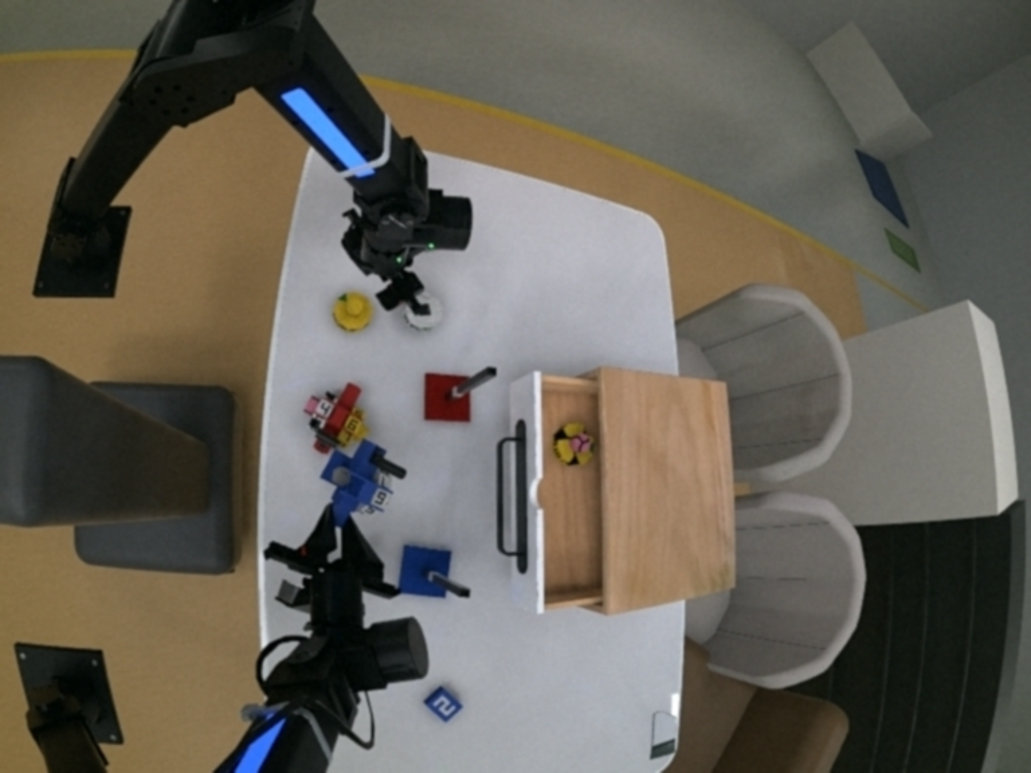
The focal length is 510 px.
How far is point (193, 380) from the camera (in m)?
1.274
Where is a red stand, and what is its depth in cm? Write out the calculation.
Pixel: (449, 388)
Endpoints: (460, 375), (460, 422)
Apparent span = 422 - 375 = 47 px
True span: about 7.7 cm
Depth = focal length * true span / apparent span = 510 * 7.7 / 47 = 83.6 cm
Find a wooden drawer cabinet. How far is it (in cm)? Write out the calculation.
Pixel: (577, 538)
Endpoints: (616, 367), (616, 614)
Apparent span = 614 - 367 = 247 px
True span: about 34.5 cm
Depth = focal length * true span / apparent span = 510 * 34.5 / 247 = 71.2 cm
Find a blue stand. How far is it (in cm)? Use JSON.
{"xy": [419, 561], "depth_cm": 73.2}
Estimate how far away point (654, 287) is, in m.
1.066
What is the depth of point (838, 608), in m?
1.040
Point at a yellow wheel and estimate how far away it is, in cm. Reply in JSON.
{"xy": [351, 316], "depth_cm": 74.4}
